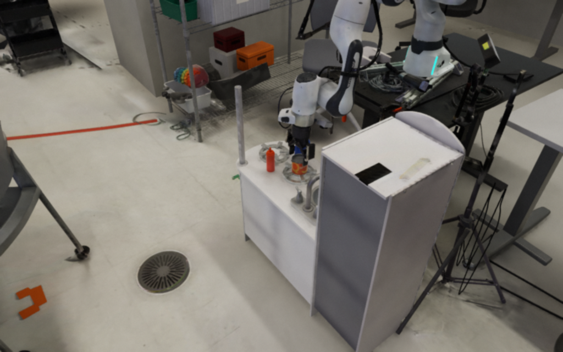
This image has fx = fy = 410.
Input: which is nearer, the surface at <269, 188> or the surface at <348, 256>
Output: The surface at <348, 256>.
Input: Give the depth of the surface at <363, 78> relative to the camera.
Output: 5.6 ft.
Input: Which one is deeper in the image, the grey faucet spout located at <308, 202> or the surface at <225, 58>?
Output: The surface at <225, 58>.
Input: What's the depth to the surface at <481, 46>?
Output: 4.0 ft.
